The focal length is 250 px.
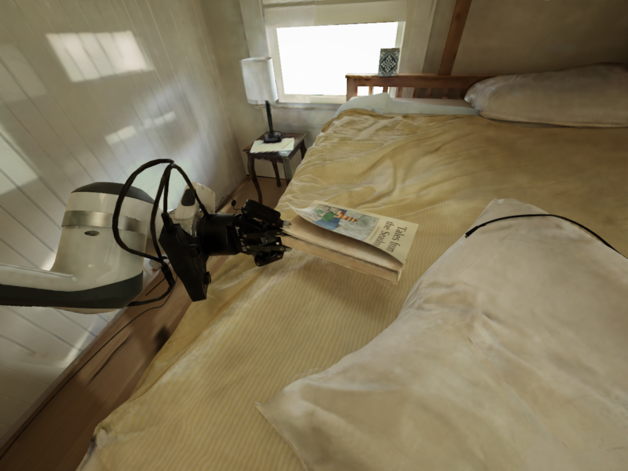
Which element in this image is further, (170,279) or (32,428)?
(32,428)

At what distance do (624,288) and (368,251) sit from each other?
323 millimetres

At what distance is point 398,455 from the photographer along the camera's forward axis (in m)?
0.23

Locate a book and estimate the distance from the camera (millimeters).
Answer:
[329, 236], 397 millimeters

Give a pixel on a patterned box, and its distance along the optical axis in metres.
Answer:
(389, 55), 1.463 metres

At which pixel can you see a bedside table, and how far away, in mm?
(278, 155), 1707 mm

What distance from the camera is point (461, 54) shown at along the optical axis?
1.46 metres

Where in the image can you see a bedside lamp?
[266, 89]

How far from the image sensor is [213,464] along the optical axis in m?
0.34

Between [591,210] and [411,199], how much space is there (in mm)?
489

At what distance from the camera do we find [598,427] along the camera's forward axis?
8.28 inches

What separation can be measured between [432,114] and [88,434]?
7.294 ft

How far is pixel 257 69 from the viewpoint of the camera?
1.54m

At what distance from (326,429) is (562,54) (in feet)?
6.88

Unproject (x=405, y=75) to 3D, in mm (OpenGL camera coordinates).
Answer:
(565, 992, -1529)

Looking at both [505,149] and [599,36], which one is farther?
[599,36]

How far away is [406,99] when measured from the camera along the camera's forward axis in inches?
61.54

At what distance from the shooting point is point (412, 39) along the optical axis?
147.4 centimetres

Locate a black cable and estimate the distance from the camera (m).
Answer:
(469, 232), 0.480 m

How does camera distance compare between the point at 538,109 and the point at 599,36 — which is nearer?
the point at 538,109

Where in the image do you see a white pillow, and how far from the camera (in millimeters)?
(580, 99), 1086 millimeters

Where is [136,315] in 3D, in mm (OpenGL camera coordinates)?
(-1044, -468, -1445)

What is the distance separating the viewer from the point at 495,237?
0.42 metres
